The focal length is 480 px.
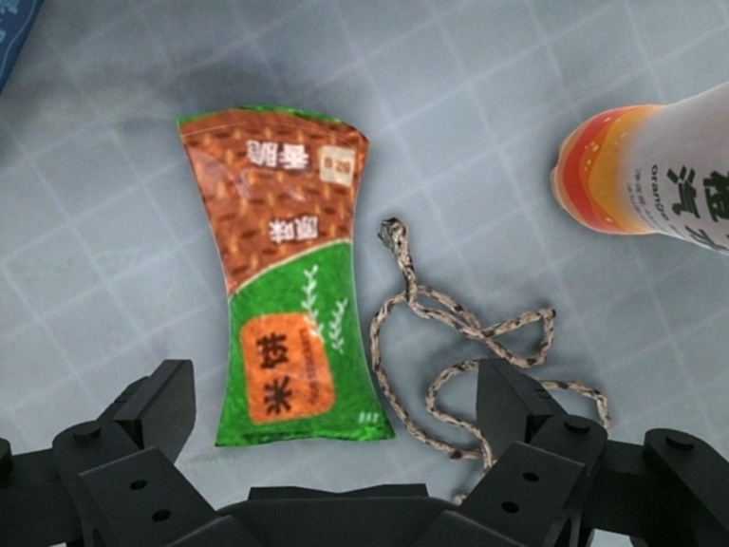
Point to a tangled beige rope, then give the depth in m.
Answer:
(393, 235), 0.280 m

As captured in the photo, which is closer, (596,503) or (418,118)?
(596,503)

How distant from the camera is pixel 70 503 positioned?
92 millimetres

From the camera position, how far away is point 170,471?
0.253ft

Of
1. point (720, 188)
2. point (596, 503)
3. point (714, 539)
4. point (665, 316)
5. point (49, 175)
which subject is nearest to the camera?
point (714, 539)

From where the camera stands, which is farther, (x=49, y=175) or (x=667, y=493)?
(x=49, y=175)

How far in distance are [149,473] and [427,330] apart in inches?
9.09

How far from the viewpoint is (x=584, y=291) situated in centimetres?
29.5

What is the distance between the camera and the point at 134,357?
11.58 inches

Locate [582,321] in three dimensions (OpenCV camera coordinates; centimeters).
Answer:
(13.5, 3.0, 29.8)

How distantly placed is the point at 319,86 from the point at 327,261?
10.0cm

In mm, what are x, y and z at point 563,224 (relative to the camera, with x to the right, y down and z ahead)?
(119, -29, 287)

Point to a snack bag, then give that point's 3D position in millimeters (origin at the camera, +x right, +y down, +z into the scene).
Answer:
(293, 165), at (-36, -54, 243)

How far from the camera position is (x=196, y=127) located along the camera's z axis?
235mm

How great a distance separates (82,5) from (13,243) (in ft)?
0.454

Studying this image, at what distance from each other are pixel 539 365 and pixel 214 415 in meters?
0.207

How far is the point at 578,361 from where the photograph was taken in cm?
30.3

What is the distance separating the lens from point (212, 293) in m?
0.288

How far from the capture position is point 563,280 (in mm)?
293
